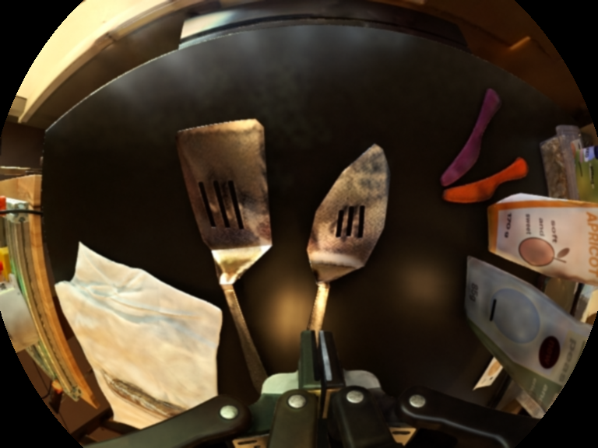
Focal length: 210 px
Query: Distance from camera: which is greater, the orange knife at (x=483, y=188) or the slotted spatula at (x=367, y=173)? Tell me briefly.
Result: I'd go with the orange knife.
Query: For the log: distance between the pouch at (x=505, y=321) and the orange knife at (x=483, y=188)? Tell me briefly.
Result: approx 13.4 centimetres
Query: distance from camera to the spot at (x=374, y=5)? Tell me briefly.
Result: Depth: 41.0 centimetres.
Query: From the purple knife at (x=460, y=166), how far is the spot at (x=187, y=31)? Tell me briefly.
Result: Roughly 79.4 centimetres.
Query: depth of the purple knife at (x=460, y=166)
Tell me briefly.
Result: 16.2 centimetres from the camera.
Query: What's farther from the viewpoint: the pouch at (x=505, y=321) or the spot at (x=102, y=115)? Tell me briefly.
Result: I think the spot at (x=102, y=115).
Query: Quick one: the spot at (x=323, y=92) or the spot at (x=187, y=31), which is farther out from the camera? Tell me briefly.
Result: The spot at (x=187, y=31), it's more distant.
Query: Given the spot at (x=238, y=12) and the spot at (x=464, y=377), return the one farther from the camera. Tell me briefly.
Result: The spot at (x=238, y=12) is more distant.
